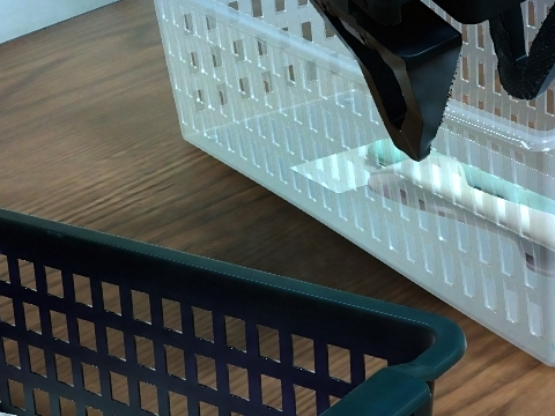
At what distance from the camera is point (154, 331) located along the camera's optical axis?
446 millimetres

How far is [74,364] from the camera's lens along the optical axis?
47.4 centimetres

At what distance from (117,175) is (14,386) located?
208 millimetres

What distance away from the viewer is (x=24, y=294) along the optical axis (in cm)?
48.0

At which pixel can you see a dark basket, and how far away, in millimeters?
[43,243], 466 millimeters

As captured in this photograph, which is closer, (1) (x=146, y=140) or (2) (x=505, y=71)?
(2) (x=505, y=71)

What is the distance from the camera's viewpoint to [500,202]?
611 millimetres

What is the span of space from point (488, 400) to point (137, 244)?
14.1 cm

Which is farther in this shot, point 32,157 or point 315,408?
point 32,157

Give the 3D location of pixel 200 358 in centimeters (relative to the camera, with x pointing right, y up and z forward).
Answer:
(-2.8, -5.6, 56.4)

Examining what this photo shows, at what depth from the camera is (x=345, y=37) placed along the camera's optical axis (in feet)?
1.626

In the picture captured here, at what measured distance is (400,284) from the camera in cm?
60.2

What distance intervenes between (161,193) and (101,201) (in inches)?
1.12

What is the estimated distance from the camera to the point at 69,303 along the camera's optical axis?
46.7 centimetres

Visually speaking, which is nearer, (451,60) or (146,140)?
(451,60)

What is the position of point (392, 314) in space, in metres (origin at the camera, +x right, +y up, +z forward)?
(0.029, -0.027, 0.386)

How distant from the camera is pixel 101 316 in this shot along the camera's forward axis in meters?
0.459

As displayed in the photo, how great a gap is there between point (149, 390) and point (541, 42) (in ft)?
0.603
